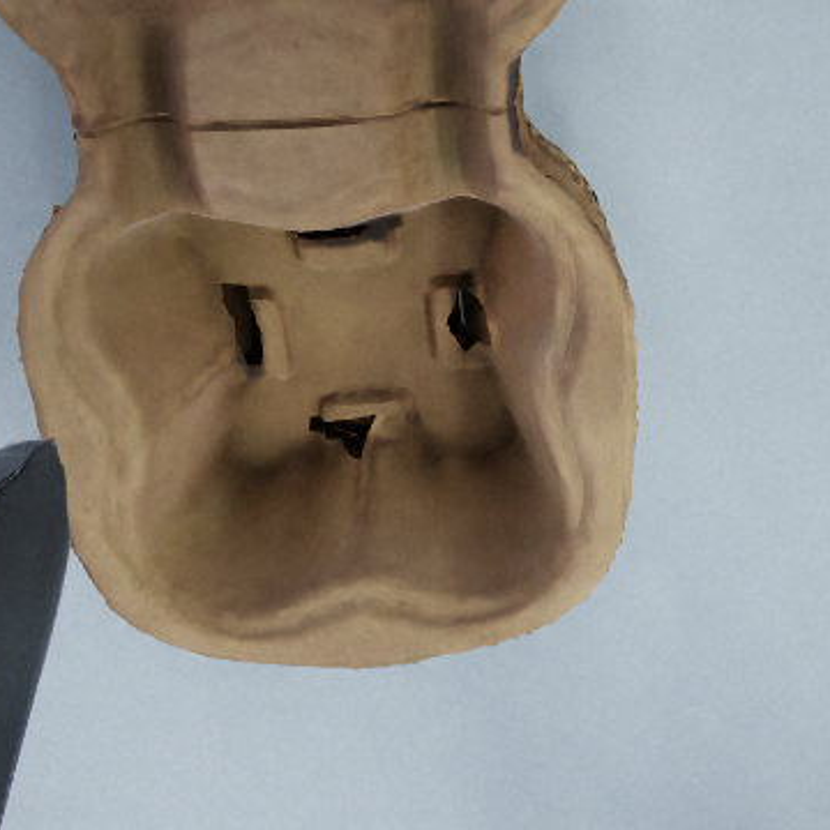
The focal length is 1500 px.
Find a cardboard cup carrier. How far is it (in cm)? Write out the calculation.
Pixel: (121, 289)
Opposite edges: (21, 348), (631, 296)
Size in the image = sqrt((631 - 21)^2 + (348 - 296)^2) = 612 px
Actual size: about 10.6 cm
Depth = focal length * actual size / size in the image = 1500 * 10.6 / 612 = 26.0 cm
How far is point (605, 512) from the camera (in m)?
0.278
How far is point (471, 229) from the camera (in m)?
0.297
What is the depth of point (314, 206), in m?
0.251
